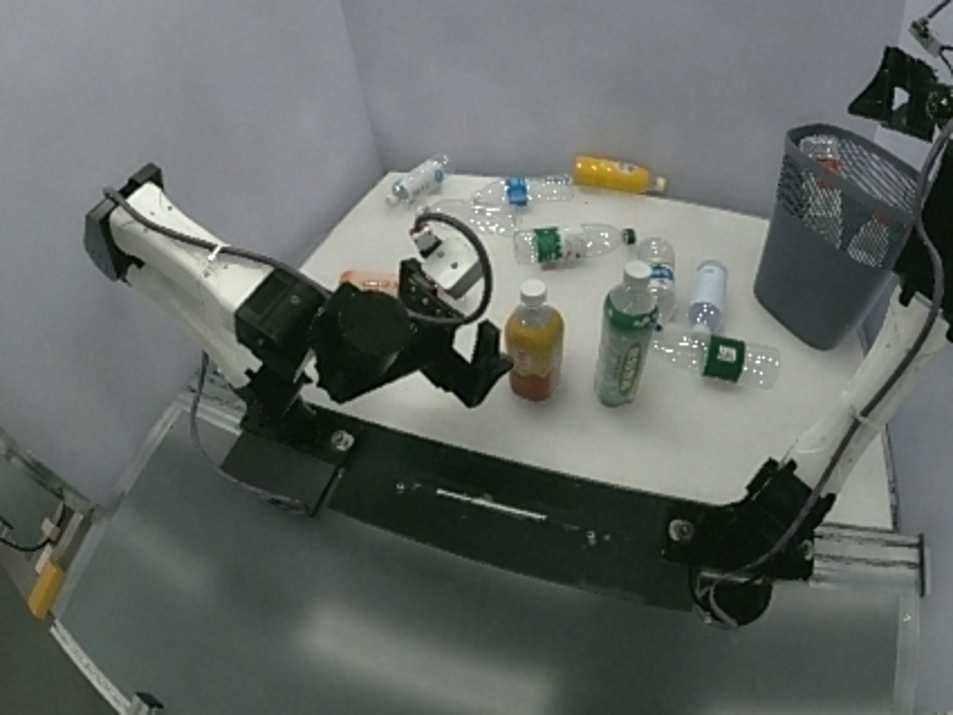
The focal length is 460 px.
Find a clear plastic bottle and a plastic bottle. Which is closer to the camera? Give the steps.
Clear plastic bottle: pixel (512, 193), depth ≈ 92.5 cm
Plastic bottle: pixel (541, 379), depth ≈ 58.8 cm
Compare the depths: 58.8 < 92.5
Answer: plastic bottle
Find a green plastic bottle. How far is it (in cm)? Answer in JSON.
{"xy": [615, 366], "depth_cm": 54.2}
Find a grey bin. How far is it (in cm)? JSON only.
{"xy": [797, 265], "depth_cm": 58.9}
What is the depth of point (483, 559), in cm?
49.3
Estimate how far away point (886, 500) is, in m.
0.447
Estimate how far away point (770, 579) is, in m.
0.426
